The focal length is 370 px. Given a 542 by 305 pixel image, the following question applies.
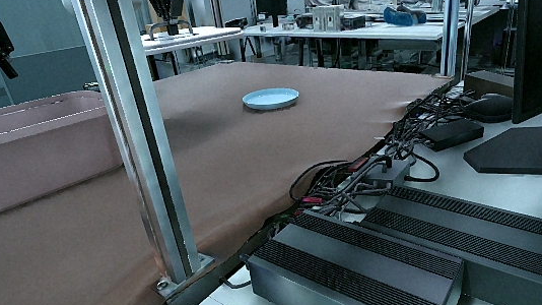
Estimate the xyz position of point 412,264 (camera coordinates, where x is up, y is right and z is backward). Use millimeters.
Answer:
(-127, 161, -406)

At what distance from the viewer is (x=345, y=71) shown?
5.041 ft

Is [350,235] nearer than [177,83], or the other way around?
[350,235]

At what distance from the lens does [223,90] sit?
1.454m

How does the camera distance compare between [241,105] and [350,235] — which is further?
[241,105]

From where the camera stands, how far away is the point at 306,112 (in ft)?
3.642

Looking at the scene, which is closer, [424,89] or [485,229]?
[485,229]

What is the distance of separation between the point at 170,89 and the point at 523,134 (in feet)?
4.139

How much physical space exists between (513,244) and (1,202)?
863 mm

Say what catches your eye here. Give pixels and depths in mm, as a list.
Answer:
- pink storage box (1, 144): 731 mm
- black box (460, 129): 822 mm
- blue plate (287, 95): 1282 mm

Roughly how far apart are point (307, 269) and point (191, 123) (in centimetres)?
79.3

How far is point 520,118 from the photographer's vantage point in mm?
540

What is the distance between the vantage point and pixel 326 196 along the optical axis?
667 millimetres

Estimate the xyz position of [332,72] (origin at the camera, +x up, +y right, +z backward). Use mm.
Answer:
(334, 261, -1544)

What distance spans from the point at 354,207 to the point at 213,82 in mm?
1102

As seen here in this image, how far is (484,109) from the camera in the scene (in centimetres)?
91.5

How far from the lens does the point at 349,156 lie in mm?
797

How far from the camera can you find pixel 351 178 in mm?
673
